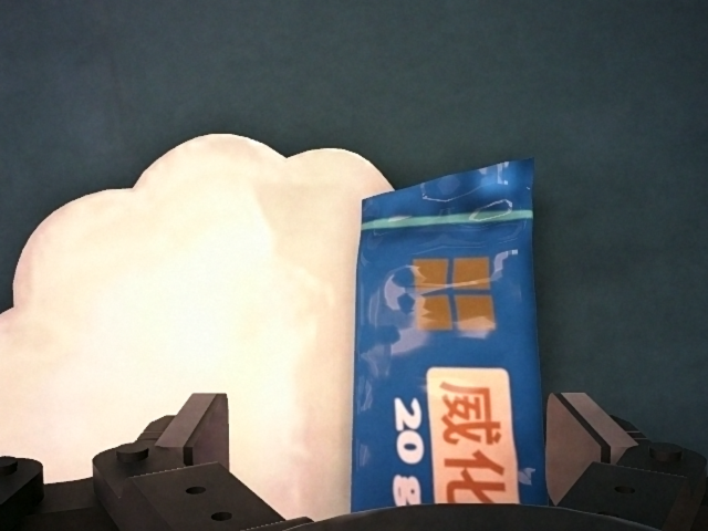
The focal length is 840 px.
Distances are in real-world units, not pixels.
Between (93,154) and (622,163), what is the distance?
6.73 inches

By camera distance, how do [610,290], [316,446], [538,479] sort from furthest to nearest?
1. [610,290]
2. [316,446]
3. [538,479]

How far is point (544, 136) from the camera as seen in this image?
27.3 cm

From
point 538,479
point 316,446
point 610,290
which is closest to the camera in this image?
point 538,479

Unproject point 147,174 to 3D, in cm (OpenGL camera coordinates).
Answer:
(-6.2, 2.7, -25.2)

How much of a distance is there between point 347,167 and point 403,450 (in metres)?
0.085

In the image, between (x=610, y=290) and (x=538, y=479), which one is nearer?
(x=538, y=479)

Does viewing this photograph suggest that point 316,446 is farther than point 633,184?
No

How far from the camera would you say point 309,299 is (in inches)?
9.93

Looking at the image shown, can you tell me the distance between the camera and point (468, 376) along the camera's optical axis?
226 mm

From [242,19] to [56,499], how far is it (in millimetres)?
191

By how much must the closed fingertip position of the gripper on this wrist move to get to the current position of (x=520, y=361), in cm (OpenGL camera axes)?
(3.7, 1.1, -4.8)

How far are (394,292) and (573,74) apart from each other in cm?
10.2

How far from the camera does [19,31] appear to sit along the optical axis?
0.909 ft

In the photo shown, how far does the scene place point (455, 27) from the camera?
0.911 ft

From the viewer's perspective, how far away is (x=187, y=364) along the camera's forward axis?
249mm

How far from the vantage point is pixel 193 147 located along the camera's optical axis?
0.830 ft

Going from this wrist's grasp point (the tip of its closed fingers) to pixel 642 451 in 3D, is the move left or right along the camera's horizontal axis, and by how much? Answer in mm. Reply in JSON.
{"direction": "right", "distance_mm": 39}

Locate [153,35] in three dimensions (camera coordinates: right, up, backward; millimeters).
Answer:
(-66, 75, -277)

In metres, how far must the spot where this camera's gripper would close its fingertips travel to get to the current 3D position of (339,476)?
0.073

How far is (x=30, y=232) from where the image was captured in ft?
0.884

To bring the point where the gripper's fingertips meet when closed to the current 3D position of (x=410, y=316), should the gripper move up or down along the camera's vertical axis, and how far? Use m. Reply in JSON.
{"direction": "up", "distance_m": 0.022}

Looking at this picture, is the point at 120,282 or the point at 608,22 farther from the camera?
the point at 608,22

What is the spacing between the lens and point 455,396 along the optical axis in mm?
226

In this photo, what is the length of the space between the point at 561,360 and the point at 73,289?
15.1 centimetres

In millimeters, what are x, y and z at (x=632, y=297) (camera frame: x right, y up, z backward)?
(88, -10, -267)

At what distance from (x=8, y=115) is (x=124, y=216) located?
60 mm
